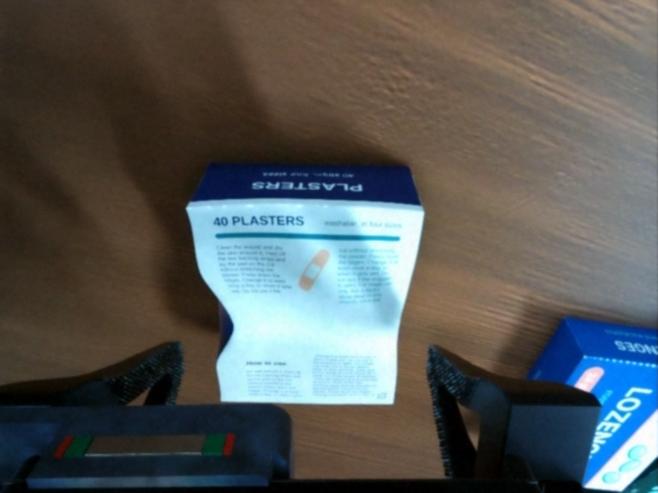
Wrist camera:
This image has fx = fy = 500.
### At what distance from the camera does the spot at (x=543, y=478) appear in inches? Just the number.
4.6

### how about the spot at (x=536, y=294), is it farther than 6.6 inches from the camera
Yes.

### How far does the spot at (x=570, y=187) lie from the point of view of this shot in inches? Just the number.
8.0

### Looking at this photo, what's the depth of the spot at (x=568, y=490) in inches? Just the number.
4.5

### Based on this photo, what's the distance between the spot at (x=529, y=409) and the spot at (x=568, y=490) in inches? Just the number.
0.9

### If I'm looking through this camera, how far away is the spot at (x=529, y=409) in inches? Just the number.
4.3

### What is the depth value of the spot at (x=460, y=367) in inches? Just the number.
6.0

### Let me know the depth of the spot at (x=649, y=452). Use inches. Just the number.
10.8

